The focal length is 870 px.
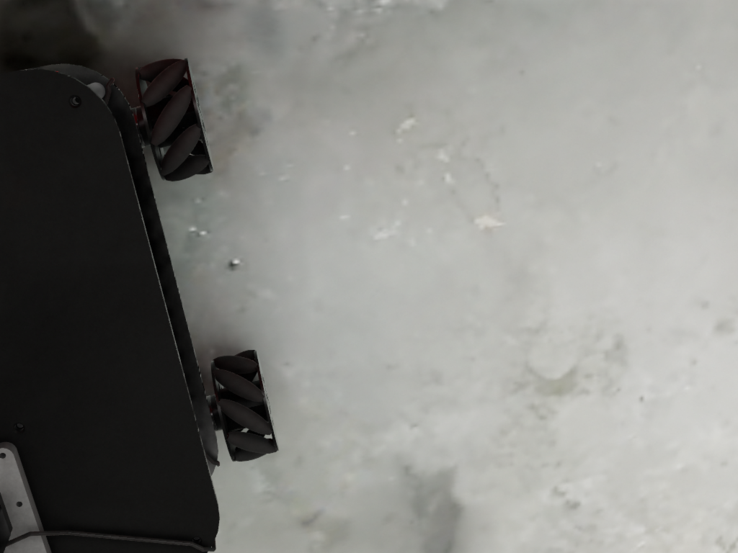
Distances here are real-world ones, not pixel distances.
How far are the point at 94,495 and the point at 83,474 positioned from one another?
1.09 inches

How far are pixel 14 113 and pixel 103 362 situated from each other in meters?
0.273

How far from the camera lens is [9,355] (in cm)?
91.5

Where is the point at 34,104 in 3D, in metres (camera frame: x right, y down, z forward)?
(-0.329, -0.169, 0.854)

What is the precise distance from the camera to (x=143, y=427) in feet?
3.155

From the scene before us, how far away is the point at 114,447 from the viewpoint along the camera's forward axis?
96.2 cm

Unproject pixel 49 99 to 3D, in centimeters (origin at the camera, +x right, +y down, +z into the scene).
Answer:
(-31.5, -17.4, 85.6)

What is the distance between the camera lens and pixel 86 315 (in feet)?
3.011

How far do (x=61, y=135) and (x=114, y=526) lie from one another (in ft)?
1.450

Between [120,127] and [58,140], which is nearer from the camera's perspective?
[58,140]

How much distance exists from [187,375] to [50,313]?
10.24 inches

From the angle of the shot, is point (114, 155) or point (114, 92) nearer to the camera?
point (114, 155)

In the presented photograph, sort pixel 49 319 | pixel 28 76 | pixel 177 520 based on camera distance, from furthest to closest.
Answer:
pixel 177 520
pixel 49 319
pixel 28 76

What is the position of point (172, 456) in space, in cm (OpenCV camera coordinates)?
(-22.1, 20.2, 97.7)

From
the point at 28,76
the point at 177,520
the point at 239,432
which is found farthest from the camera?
the point at 239,432

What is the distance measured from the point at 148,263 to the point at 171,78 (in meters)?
0.255

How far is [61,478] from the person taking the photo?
0.961m

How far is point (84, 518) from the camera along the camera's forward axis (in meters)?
0.978

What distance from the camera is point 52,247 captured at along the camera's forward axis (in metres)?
0.893

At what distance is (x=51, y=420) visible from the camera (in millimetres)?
941

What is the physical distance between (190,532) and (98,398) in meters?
0.196

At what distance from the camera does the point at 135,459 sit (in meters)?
0.970

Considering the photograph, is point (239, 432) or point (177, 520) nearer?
point (177, 520)
